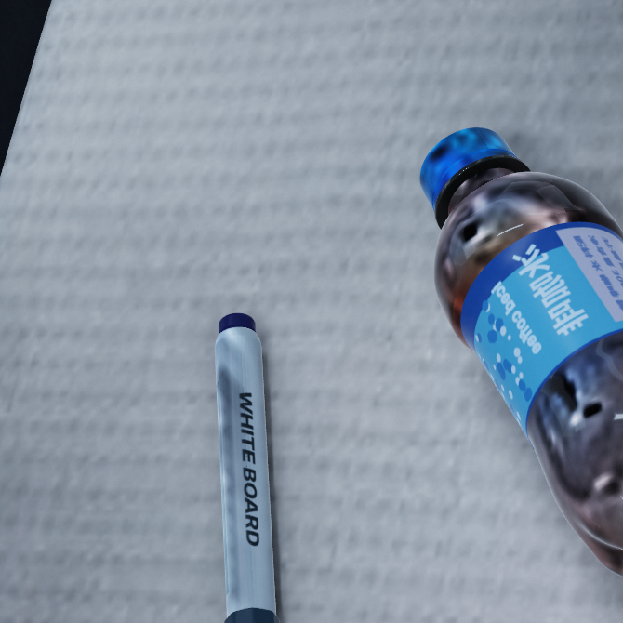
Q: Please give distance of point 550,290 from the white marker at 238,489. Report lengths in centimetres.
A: ~12.9 cm.
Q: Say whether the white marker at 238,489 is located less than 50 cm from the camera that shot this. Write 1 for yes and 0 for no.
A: 0
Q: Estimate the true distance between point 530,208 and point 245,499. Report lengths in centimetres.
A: ~13.0 cm.
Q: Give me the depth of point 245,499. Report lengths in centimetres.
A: ~83.7 cm.
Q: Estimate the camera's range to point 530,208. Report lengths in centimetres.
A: ~78.2 cm.
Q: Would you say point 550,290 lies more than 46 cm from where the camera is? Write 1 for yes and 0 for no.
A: 1
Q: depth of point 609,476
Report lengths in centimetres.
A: ~72.6 cm.
